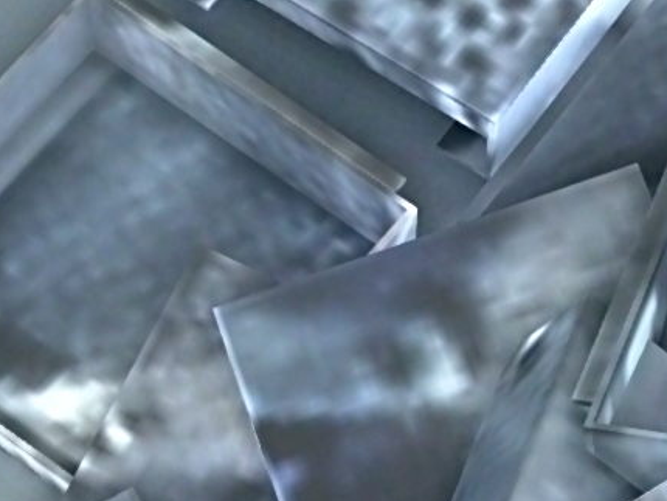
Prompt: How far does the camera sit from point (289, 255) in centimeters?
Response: Approximately 51.8 centimeters.

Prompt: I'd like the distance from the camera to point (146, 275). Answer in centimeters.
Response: Approximately 51.7 centimeters.

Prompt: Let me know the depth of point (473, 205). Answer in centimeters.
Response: Approximately 51.9 centimeters.

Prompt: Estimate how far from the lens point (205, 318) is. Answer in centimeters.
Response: Approximately 49.0 centimeters.

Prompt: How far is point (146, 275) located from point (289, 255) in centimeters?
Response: Approximately 1.5 centimeters.

